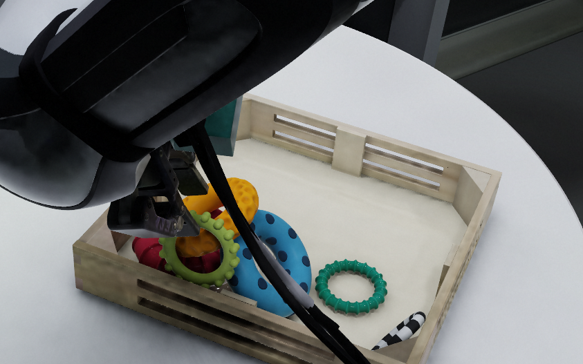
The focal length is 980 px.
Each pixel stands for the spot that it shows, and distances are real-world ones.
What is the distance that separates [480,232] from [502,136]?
20.0cm

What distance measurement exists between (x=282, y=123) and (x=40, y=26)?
1.936 ft

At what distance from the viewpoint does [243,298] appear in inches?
30.71

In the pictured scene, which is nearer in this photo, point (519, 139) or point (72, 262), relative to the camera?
point (72, 262)

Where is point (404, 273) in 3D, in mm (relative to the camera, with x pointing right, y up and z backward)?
(104, -83, -893)

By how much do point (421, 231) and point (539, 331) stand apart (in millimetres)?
151

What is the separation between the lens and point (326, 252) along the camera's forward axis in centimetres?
90.6

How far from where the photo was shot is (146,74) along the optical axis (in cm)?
36.1

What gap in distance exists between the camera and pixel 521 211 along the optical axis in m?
0.980

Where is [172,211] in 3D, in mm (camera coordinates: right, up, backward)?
(-87, -22, -712)

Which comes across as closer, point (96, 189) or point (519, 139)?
point (96, 189)

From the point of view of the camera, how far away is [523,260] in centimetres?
92.4

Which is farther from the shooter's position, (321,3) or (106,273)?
(106,273)

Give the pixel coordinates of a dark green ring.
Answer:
[326, 273]

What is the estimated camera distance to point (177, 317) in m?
0.811

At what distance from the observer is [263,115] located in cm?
100.8

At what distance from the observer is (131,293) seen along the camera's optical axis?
81.5cm

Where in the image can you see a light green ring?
[227, 263]

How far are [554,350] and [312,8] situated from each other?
60.5 cm
